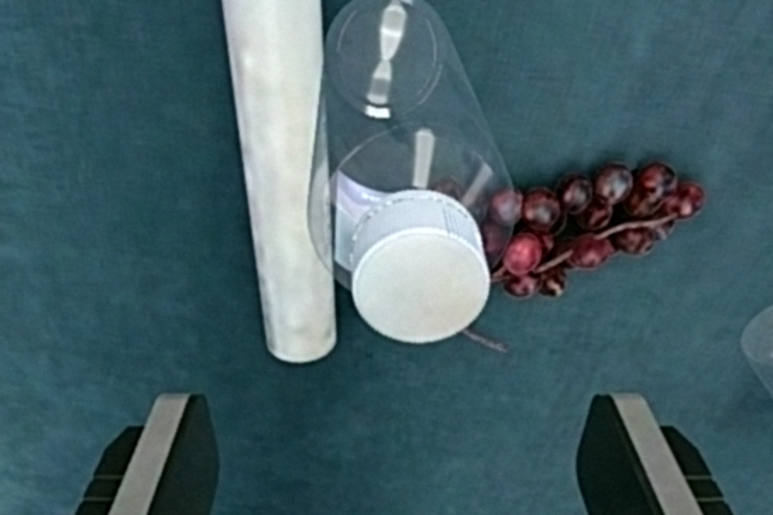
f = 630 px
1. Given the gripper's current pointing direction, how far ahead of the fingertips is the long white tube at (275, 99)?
Approximately 0.181 m
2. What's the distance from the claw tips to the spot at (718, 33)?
Approximately 0.265 m
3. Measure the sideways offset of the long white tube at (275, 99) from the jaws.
Left: 0.045 m
